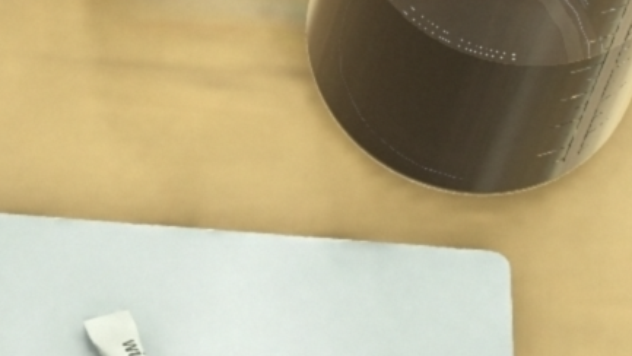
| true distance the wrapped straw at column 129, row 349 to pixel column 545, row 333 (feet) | 0.4 |
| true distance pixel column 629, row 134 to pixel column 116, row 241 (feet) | 0.5 |
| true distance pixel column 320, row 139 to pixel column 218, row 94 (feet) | 0.1 |
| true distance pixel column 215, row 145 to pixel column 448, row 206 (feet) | 0.2 |
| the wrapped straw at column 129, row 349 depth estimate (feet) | 5.0 |
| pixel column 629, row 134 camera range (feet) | 5.3 |
